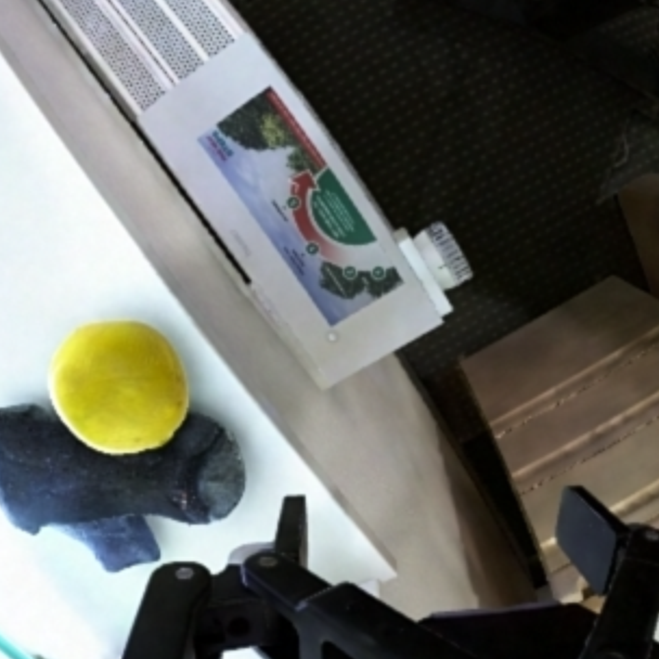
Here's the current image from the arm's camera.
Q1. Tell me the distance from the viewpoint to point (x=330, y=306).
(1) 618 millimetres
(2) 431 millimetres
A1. 2

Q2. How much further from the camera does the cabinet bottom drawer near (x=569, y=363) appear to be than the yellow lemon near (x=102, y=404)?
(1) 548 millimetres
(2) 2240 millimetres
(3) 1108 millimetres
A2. 1

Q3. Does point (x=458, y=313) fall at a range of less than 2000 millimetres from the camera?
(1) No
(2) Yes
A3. 2

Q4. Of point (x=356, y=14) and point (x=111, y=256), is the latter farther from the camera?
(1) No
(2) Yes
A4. 1

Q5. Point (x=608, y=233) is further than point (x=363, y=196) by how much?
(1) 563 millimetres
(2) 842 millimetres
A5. 1

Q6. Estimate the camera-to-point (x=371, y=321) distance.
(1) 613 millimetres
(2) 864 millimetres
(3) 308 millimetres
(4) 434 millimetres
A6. 4

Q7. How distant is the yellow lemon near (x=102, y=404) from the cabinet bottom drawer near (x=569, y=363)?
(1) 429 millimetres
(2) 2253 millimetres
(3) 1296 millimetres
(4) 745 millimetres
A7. 4

